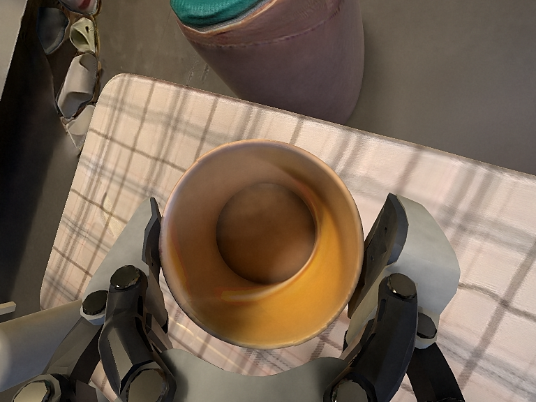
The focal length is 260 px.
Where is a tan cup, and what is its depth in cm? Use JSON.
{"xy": [271, 262], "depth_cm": 18.8}
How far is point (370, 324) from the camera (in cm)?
6.9
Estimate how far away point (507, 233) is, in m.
0.20
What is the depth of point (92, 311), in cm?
7.6
